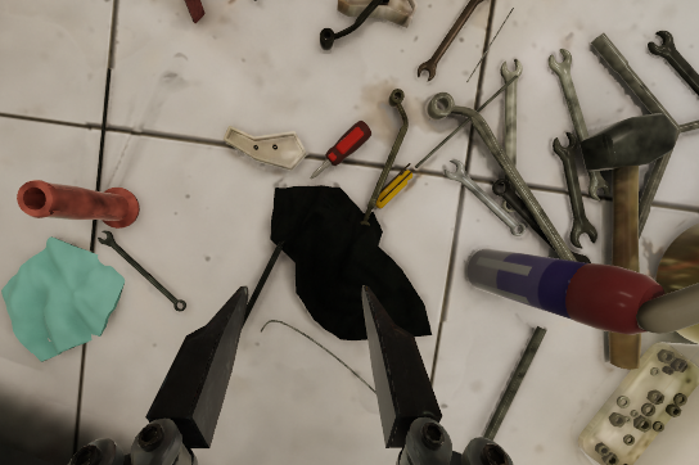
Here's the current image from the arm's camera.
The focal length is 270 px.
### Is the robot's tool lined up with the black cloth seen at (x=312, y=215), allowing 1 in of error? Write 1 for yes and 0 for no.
0

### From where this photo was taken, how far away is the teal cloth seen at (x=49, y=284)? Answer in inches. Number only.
10.9

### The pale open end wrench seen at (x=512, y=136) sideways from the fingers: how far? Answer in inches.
right 8.2

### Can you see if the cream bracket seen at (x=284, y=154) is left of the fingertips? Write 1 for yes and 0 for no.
1

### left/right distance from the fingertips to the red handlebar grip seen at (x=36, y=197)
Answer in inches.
left 8.3

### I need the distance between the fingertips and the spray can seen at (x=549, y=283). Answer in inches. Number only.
8.1

